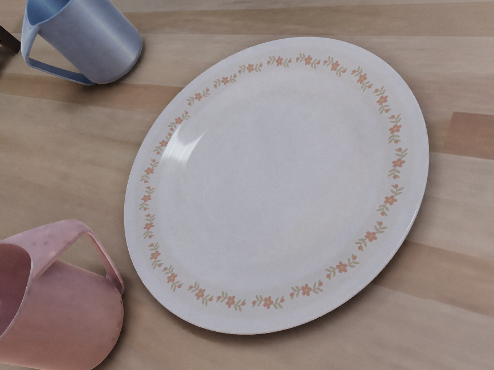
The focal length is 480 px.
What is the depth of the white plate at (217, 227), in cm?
36.1
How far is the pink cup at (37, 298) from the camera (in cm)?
34.0
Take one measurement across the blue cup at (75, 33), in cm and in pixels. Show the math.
True size ≈ 10.9 cm
Edges: (36, 69), (111, 2)
Size in pixels = √((111 - 36)² + (69 - 2)²) = 101 px
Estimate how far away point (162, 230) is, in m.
0.394
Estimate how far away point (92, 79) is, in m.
0.536
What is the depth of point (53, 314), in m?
0.321
